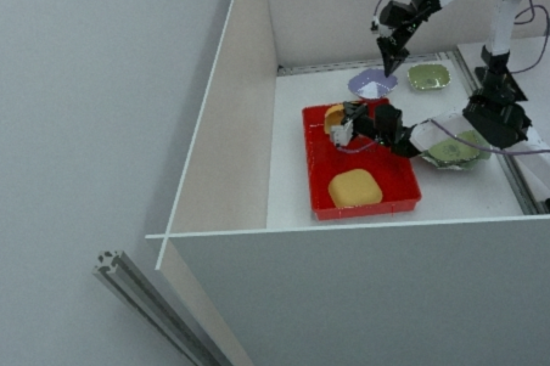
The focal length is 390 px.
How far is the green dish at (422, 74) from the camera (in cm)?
137.0
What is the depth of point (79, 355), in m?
0.480
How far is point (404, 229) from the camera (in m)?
0.454
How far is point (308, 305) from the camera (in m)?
0.617
